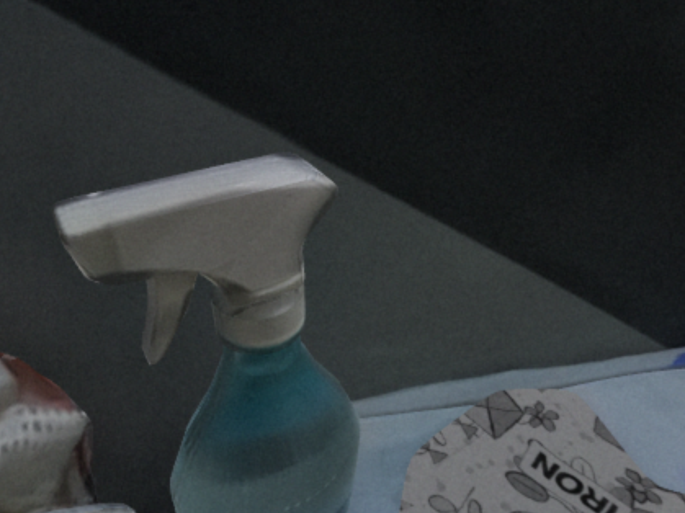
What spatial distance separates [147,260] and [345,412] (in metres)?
0.127

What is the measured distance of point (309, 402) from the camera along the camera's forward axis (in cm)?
20.4

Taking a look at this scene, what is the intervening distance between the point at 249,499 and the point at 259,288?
9.6cm

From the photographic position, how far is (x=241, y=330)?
0.170m

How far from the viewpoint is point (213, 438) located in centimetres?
19.5

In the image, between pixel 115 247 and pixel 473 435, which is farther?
pixel 473 435

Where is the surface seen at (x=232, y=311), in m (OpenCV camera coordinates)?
(-0.037, 0.019, 0.168)

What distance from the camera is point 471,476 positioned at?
0.307m

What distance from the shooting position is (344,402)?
0.745ft

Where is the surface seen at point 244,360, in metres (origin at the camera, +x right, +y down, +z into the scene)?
(-0.036, 0.038, 0.181)

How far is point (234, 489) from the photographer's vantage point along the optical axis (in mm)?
199

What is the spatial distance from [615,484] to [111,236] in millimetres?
322

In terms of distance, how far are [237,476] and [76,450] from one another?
0.138 metres

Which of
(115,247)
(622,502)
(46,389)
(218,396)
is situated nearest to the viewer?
(115,247)

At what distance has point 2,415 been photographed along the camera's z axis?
0.724 ft

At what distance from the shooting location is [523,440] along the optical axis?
0.330 metres

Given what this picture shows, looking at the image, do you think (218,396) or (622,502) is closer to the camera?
(218,396)
